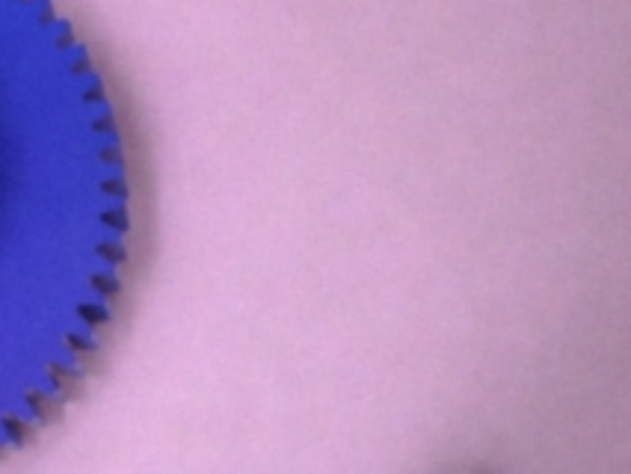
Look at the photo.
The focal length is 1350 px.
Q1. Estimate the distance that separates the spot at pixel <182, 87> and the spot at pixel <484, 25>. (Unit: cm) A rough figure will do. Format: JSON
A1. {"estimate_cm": 3}

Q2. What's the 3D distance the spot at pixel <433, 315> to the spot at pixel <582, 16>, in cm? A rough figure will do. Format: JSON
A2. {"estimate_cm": 4}

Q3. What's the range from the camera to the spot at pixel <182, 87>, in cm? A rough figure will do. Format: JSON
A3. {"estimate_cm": 14}

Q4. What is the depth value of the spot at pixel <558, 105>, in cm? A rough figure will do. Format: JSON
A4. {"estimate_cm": 14}

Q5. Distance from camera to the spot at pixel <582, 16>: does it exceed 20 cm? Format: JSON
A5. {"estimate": false}

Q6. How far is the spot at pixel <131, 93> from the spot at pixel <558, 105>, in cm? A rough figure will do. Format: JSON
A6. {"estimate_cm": 4}

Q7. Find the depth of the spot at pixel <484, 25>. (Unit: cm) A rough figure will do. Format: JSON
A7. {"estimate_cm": 15}

